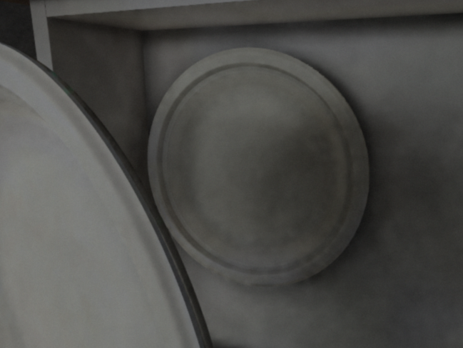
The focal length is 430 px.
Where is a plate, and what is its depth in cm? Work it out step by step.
Pixel: (223, 146)
Edge pixels: (258, 48), (258, 286)
Span in pixels = 286 - 48 = 238 px
Real span: about 17.4 cm
Distance from the camera = focal length * real span / span in pixels = 430 * 17.4 / 238 = 31.4 cm
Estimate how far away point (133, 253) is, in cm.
8.5
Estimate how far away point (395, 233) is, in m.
0.300
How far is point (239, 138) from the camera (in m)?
0.331
